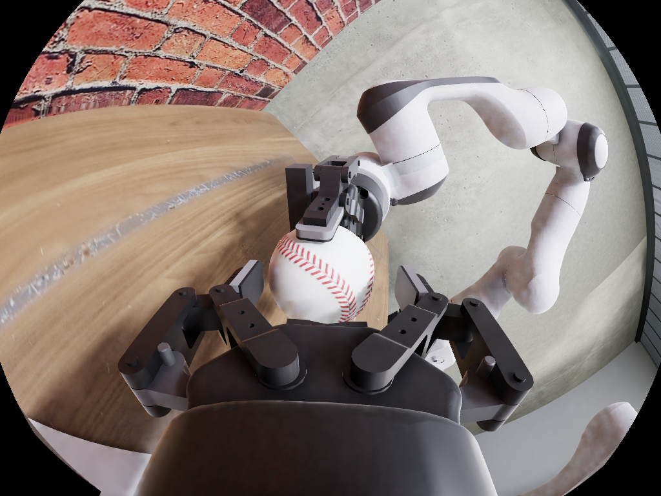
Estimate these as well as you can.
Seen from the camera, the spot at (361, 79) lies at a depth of 75.0 centimeters.
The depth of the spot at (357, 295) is 14.1 centimeters.
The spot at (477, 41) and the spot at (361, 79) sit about 52.0 centimeters from each other.
